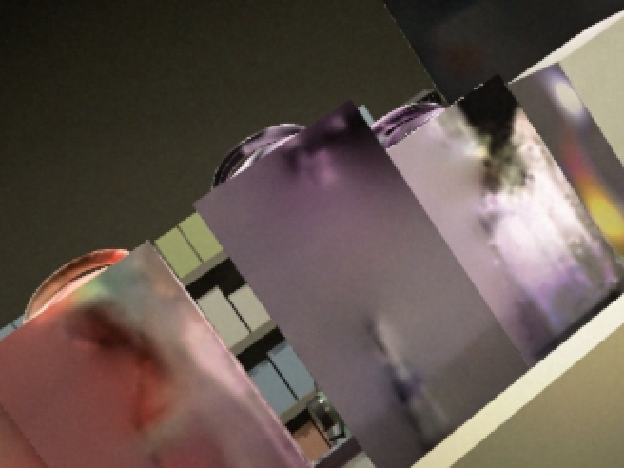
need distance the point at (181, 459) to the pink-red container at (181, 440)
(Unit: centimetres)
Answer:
About 1.0 centimetres
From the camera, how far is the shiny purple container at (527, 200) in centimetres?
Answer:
About 40.8 centimetres
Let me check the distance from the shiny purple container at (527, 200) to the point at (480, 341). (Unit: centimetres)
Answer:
About 8.4 centimetres
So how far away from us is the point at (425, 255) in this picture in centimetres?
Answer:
About 39.7 centimetres
